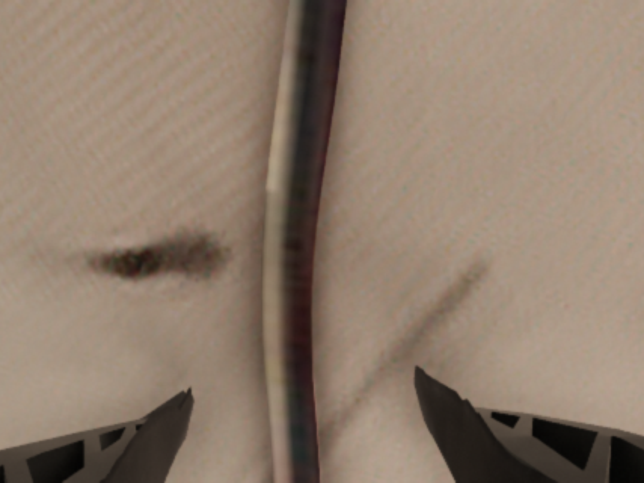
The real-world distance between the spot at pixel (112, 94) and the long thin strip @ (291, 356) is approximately 0.068 m.
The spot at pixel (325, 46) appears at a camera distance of 0.110 m.
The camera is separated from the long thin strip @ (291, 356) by 0.114 m.
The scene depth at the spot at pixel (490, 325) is 0.121 m.
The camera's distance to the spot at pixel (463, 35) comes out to 0.114 m.
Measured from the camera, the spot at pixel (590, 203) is 0.119 m away.
